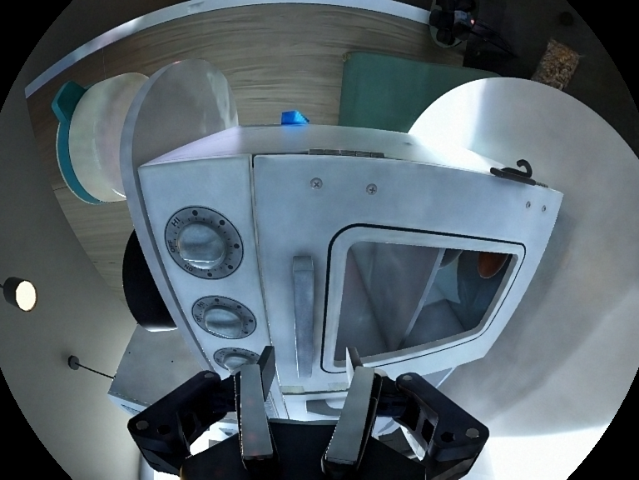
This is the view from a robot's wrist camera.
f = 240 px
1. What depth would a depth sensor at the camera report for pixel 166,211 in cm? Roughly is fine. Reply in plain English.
Close to 13 cm.
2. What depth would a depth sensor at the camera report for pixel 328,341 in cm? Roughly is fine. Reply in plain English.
Close to 19 cm.
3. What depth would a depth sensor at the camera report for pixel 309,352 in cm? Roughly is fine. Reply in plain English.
Close to 16 cm.
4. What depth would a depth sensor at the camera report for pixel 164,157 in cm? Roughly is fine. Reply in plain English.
Close to 13 cm.
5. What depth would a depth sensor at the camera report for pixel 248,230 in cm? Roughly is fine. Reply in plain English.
Close to 14 cm.
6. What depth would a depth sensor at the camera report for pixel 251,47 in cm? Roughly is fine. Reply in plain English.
Close to 98 cm.
